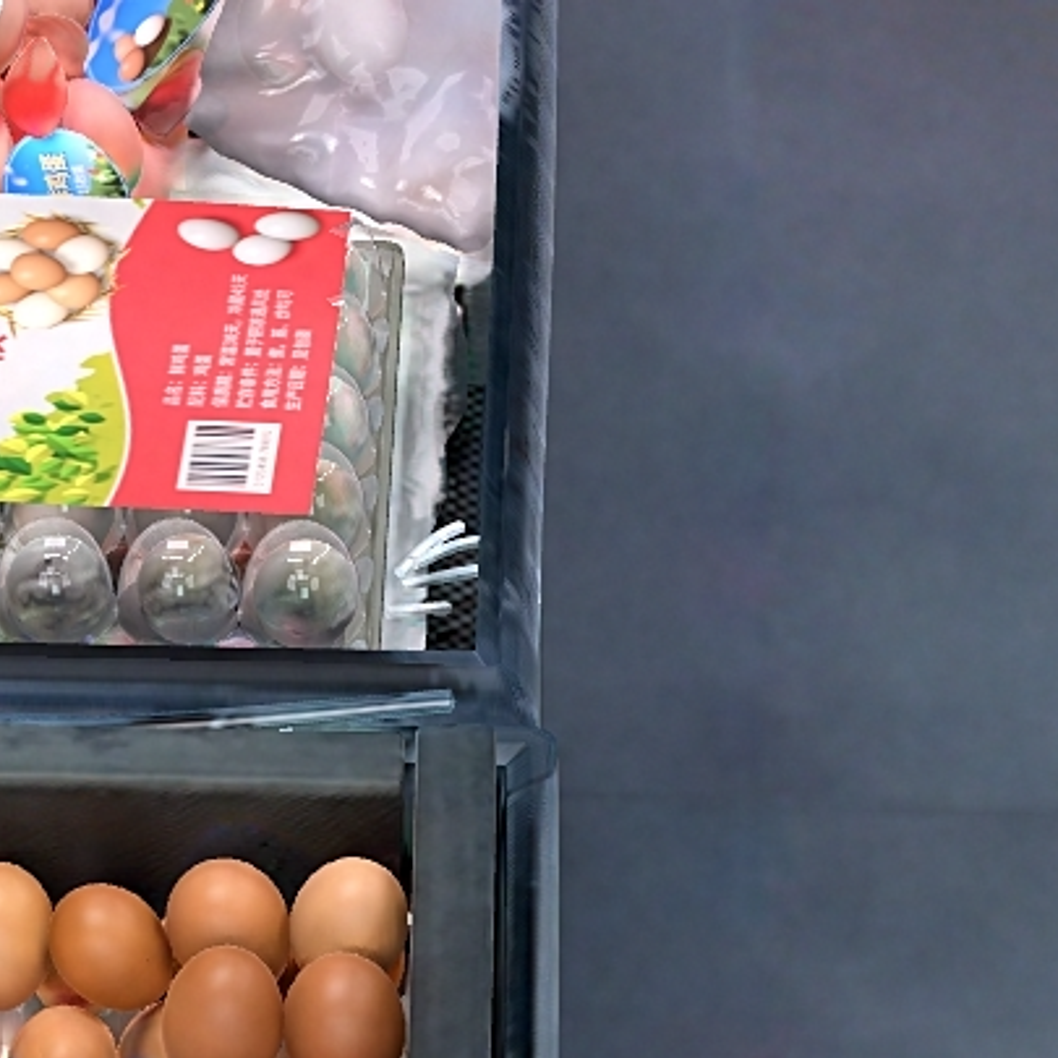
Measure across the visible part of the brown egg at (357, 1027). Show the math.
Physical size ≈ 4.1 cm
Endpoints: (284, 1027), (404, 1027)
Size in pixels = 404 - 284 = 120 px
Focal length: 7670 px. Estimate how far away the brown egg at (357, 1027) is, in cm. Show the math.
Depth = focal length · physical size / size in pixels = 7670 · 4.1 / 120 = 262.1 cm
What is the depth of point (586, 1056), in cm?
383.3
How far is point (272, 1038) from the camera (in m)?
2.646
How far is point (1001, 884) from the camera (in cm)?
392.6
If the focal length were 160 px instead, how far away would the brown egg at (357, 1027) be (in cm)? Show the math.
Depth = focal length · physical size / size in pixels = 160 · 4.1 / 120 = 5.5 cm
